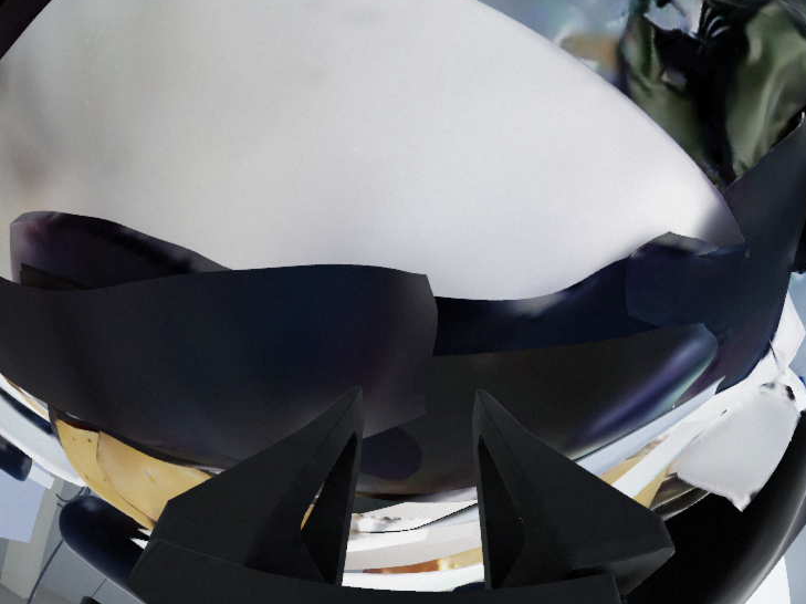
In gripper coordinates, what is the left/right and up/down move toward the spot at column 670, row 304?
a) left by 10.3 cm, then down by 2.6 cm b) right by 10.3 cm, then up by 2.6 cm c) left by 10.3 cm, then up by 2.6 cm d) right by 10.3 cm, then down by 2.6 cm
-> b) right by 10.3 cm, then up by 2.6 cm
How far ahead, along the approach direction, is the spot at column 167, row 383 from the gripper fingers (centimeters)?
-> 1.5 cm.
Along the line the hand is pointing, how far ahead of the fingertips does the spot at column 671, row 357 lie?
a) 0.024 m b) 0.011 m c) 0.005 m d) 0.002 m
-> a) 0.024 m
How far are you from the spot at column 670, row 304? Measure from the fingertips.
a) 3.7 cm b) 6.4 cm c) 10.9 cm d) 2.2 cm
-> c) 10.9 cm
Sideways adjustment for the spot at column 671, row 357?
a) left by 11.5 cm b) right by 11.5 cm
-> b) right by 11.5 cm
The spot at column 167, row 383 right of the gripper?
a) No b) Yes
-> a) No
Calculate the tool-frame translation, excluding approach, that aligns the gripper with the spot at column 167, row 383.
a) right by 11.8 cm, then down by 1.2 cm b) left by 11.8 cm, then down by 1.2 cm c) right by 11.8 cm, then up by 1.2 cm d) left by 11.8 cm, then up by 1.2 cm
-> b) left by 11.8 cm, then down by 1.2 cm
